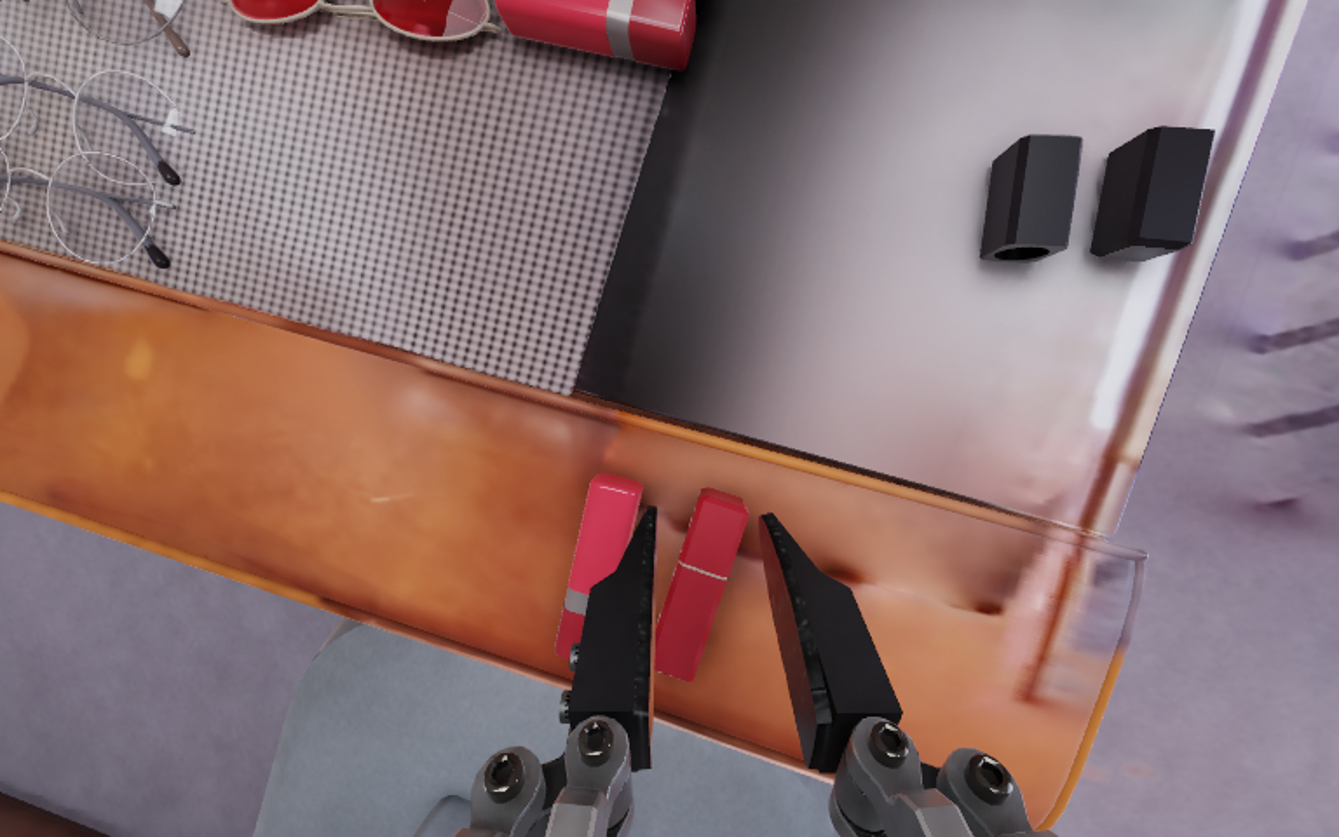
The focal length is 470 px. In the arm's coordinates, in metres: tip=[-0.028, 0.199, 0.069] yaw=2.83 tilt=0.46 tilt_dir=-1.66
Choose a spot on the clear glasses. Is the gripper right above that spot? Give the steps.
Clear glasses: pixel (88, 187)
Spot straight below the gripper: (711, 474)
Offset right in the picture ~ -0.284 m
Offset up in the picture ~ 0.128 m
Picture right, in the arm's axes = (cos(yaw), sin(yaw)) = (cos(2.83), sin(2.83)) = (-0.952, 0.307)
Picture up, in the arm's axes = (-sin(yaw), cos(yaw)) = (-0.307, -0.952)
Move = offset right * picture right + offset up * picture up = -0.284 * (-0.952, 0.307) + 0.128 * (-0.307, -0.952) = (0.231, -0.209) m
Goal = tip + move = (-0.028, 0.199) + (0.231, -0.209) = (0.203, -0.010) m
Distance to move = sqrt(0.231**2 + (-0.209)**2) = 0.312 m
Lined up (within 0.02 m)? 0.312 >= 0.02, so no
